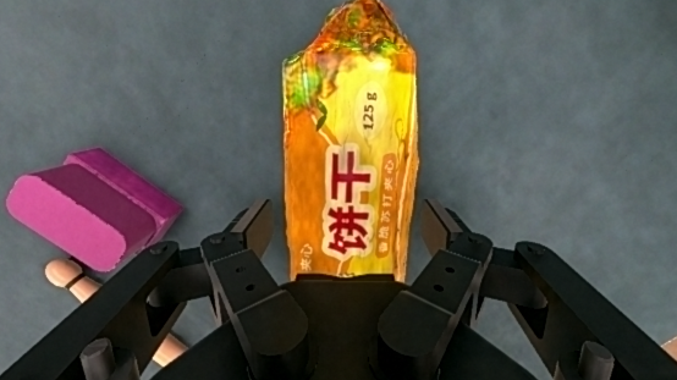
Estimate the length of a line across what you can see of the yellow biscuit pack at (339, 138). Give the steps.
Physical span ≈ 5.3 cm
Opposite edges: (284, 140), (416, 137)
Apparent span = sqrt((416 - 284)^2 + (140 - 137)^2) = 132 px
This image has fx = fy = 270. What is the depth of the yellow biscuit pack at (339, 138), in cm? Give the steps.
Distance = focal length * physical span / apparent span = 270 * 5.3 / 132 = 10.8 cm
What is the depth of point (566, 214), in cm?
17.3
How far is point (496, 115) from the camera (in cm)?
15.9
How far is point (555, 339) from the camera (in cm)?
7.4
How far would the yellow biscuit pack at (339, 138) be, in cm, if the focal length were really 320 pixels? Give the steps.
Distance = focal length * physical span / apparent span = 320 * 5.3 / 132 = 12.8 cm
